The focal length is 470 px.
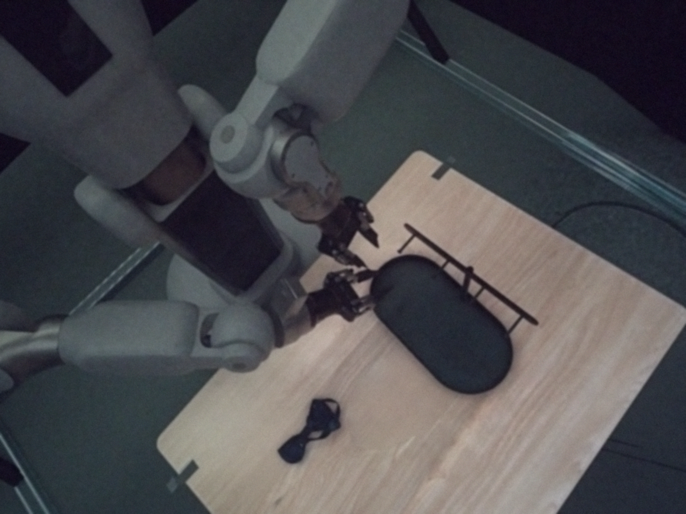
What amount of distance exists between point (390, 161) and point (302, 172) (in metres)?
1.340

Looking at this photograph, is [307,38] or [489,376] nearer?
[307,38]

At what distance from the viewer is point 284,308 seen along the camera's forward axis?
69.3 centimetres

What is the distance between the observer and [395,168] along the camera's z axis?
5.759ft

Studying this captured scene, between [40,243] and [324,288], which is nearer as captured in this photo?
[324,288]

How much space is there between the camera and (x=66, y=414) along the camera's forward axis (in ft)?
5.308

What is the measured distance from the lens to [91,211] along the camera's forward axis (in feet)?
2.358

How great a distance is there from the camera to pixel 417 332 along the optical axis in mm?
875

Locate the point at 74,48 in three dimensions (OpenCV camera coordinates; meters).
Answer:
(-0.283, -0.220, 0.494)

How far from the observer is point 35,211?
1.988 metres

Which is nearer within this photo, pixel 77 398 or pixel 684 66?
pixel 684 66

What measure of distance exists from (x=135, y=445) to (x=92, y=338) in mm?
1078

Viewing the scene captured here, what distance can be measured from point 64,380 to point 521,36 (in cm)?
216.4

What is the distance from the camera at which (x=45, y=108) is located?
51.3 cm

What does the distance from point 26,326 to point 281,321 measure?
0.373 meters

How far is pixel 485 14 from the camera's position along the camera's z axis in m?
1.921

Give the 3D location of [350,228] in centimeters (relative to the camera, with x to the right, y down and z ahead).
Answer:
(1.1, -4.0, 66.0)
